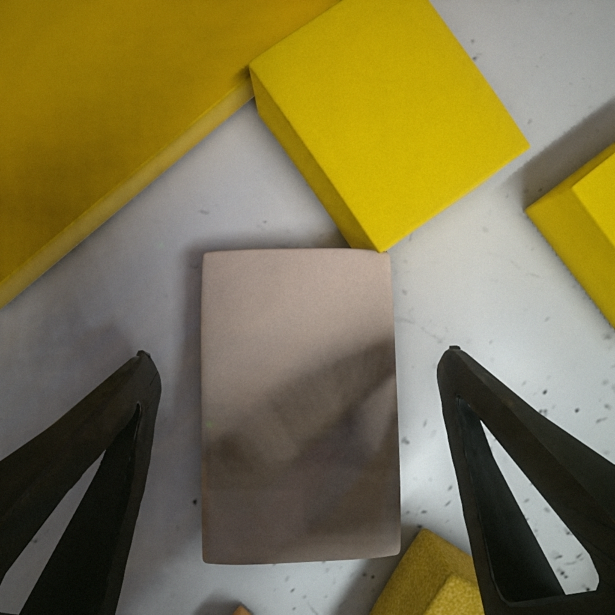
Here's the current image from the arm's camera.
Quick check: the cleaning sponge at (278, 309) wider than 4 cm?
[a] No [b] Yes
[b] Yes

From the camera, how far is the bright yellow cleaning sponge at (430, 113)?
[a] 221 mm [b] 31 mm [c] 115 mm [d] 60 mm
[c] 115 mm

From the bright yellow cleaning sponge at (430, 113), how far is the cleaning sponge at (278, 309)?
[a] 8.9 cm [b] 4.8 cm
[a] 8.9 cm

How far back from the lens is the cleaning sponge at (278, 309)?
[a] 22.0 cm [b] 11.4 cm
[b] 11.4 cm

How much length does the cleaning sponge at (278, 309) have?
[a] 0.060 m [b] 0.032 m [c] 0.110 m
[c] 0.110 m

